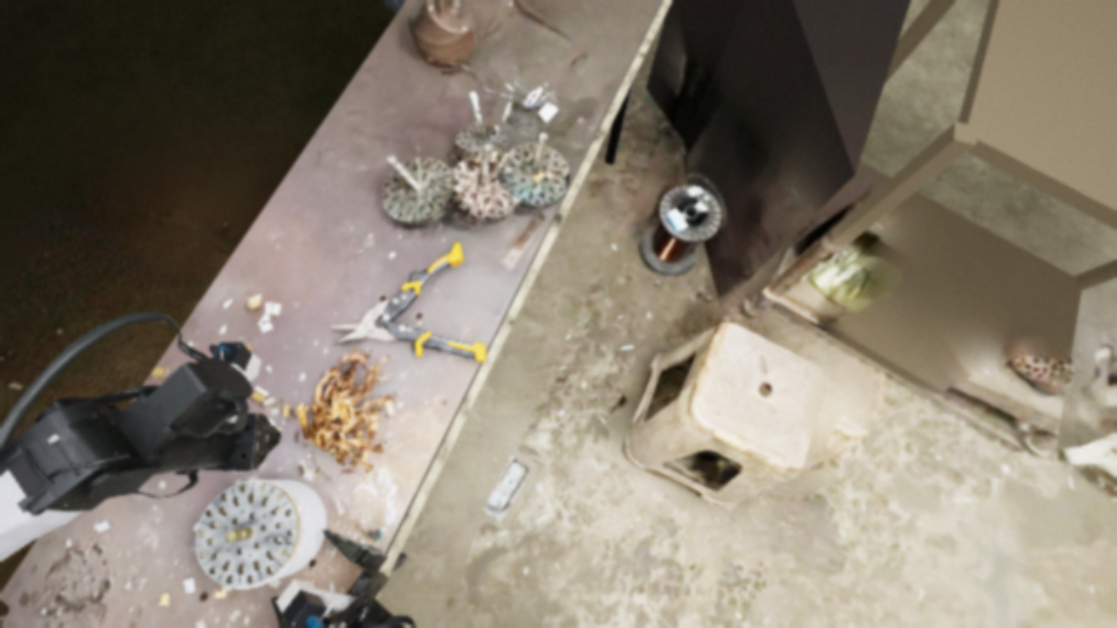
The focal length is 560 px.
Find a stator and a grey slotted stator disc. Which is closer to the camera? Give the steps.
Stator: pixel (424, 175), depth ~ 93.2 cm
Grey slotted stator disc: pixel (231, 552), depth ~ 69.9 cm
Comparison: 69.9 < 93.2
Closer to the camera: grey slotted stator disc
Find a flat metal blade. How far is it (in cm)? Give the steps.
Location: (517, 253)
Endpoints: (504, 266), (544, 216)
Size in pixels = sqrt((544 - 504)**2 + (266 - 216)**2) = 64 px
Real size ~ 11.4 cm
Depth = focal length * real size / size in pixels = 560 * 11.4 / 64 = 99.8 cm
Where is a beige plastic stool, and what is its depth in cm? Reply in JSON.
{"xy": [751, 407], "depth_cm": 115.2}
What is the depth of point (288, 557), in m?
0.704
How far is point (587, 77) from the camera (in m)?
1.049
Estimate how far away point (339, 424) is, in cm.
82.6
